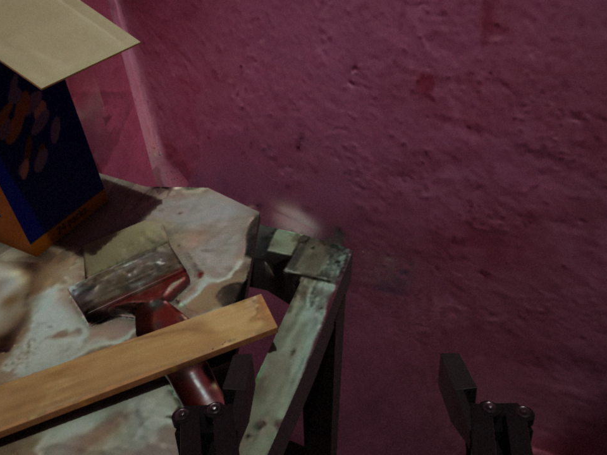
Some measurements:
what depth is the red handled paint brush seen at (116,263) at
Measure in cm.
Around 41.8 cm.

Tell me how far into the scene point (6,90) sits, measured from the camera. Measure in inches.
Around 14.9 in.

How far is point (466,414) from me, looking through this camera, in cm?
Around 14.7 cm.

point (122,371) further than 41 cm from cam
No.

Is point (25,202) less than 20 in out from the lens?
Yes.

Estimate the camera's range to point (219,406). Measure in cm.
Around 15.2 cm.

